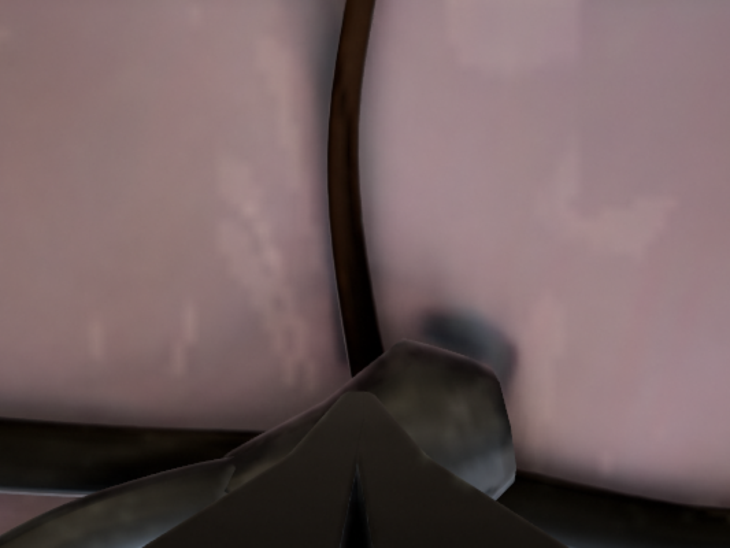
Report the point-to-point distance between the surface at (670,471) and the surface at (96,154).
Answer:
approx 13.2 cm
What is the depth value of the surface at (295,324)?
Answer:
Depth: 18.5 cm.
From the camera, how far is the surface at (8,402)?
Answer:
Estimated at 17.3 cm.
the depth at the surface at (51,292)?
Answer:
Estimated at 17.3 cm.
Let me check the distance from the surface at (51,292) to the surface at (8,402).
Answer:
They're about 2.2 cm apart.
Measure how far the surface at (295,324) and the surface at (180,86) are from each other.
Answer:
Approximately 5.2 cm.
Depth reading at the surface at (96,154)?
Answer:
Around 17.7 cm.
